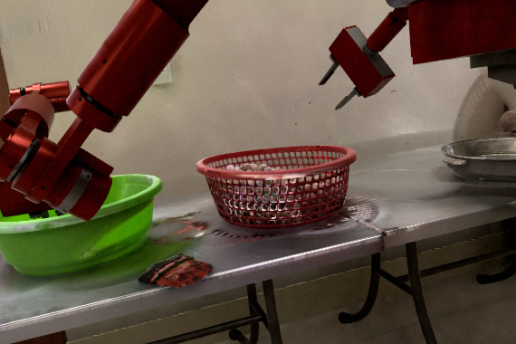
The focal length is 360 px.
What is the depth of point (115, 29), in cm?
36.8
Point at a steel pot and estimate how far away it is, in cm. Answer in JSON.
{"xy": [513, 162], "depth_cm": 82.7}
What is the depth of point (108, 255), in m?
0.72
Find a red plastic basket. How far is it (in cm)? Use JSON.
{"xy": [252, 176], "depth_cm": 71.2}
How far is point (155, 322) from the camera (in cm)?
130.3
